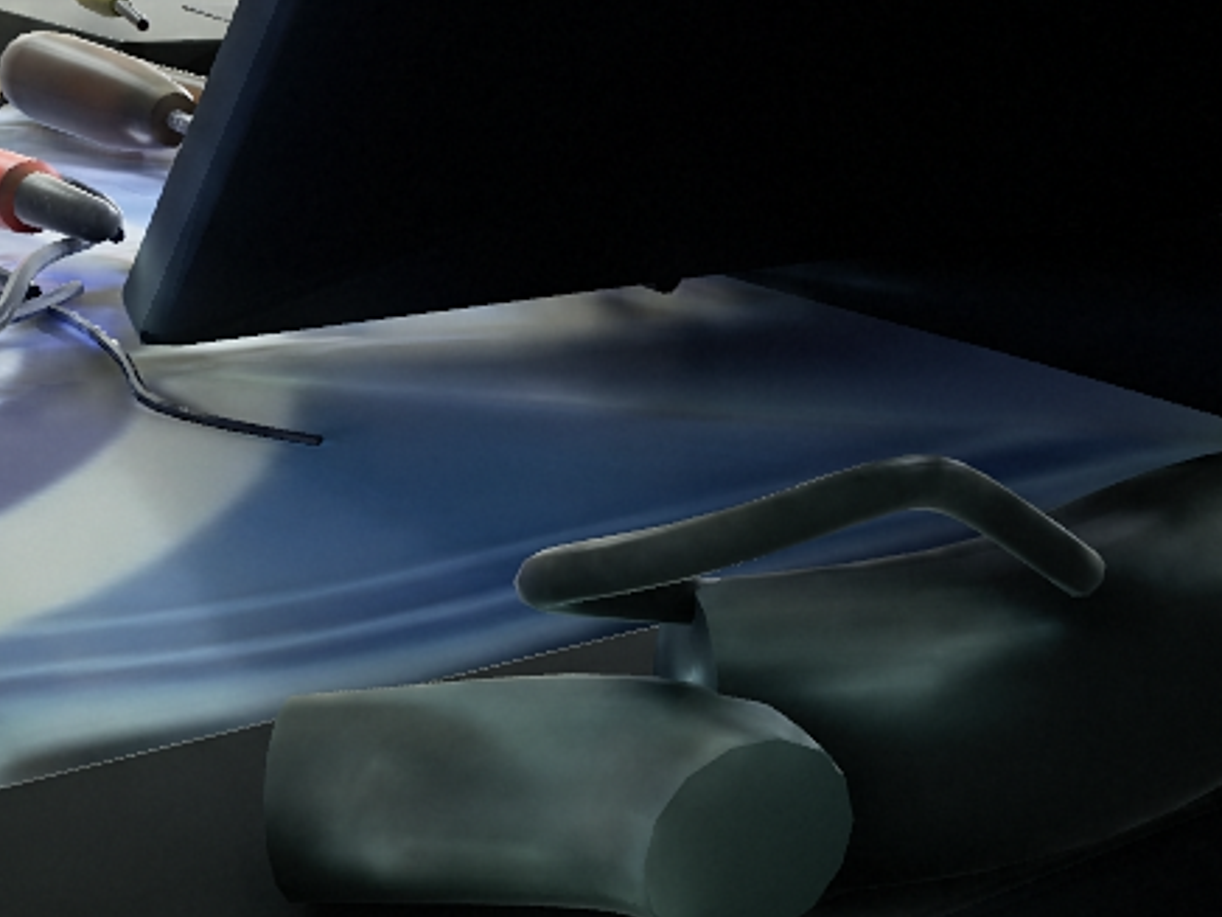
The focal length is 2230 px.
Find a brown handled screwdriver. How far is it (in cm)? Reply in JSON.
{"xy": [54, 88], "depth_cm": 73.4}
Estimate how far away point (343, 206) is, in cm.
46.3
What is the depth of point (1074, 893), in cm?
25.9
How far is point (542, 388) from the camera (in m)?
0.483
